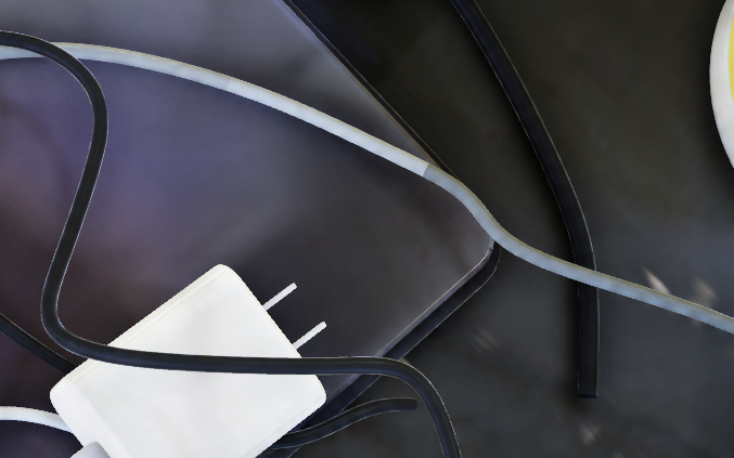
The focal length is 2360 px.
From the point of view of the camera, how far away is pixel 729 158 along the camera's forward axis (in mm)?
664

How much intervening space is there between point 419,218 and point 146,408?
10.3 centimetres

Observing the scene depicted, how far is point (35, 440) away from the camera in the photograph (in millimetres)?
585

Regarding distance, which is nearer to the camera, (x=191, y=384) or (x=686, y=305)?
(x=191, y=384)

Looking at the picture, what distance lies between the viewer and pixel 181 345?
1.856ft

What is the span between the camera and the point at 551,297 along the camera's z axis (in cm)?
64.5

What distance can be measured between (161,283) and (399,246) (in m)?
0.07

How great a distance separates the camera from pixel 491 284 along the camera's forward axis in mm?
641

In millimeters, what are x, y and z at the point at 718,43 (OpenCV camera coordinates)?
(99, -52, 664)

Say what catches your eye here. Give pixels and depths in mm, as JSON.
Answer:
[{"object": "long white cable", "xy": [485, 220], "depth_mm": 612}]

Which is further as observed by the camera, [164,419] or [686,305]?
[686,305]

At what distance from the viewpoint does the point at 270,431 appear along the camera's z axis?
56.8 cm

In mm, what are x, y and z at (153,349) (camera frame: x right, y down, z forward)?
(-51, 29, 564)

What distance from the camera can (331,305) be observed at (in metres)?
0.61

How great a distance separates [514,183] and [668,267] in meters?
0.05

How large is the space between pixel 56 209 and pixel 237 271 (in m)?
0.05

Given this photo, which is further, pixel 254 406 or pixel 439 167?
pixel 439 167

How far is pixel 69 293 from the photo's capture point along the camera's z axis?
1.954 feet
